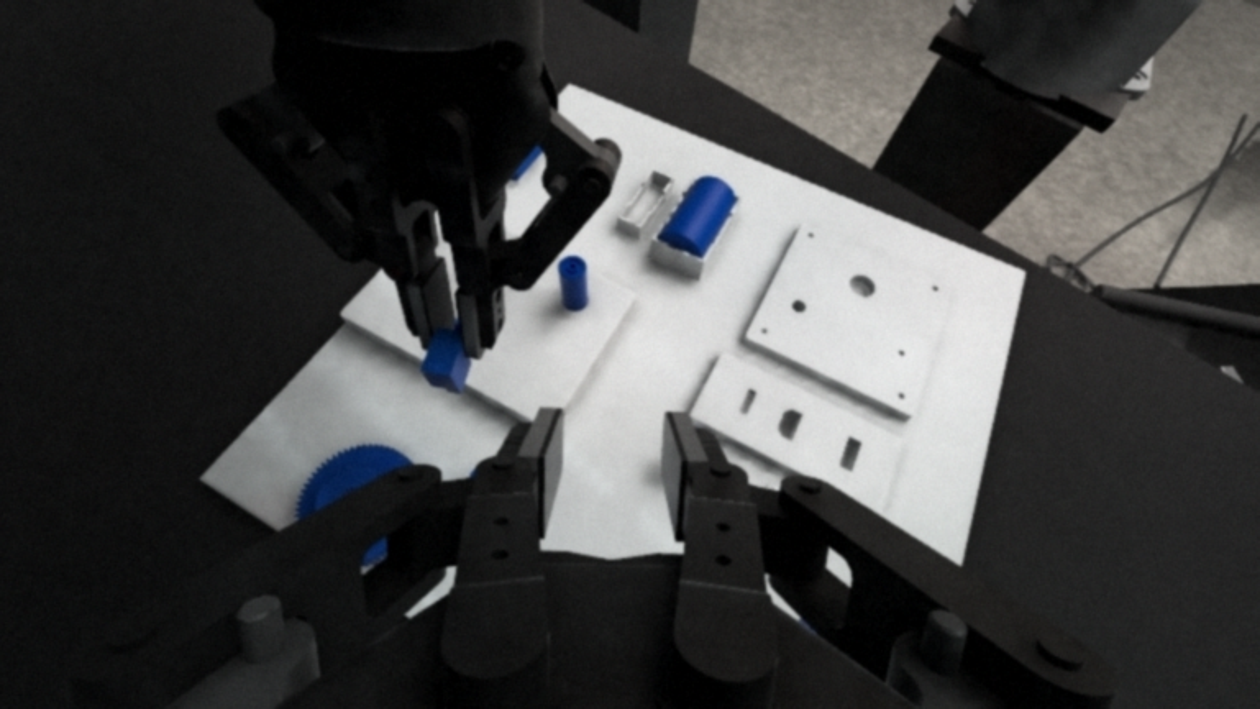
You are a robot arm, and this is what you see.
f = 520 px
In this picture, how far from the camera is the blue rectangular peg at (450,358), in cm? About 21.5cm.
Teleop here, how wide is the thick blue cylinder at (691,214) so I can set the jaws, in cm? About 3.3cm.
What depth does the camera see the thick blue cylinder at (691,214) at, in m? About 0.339m.
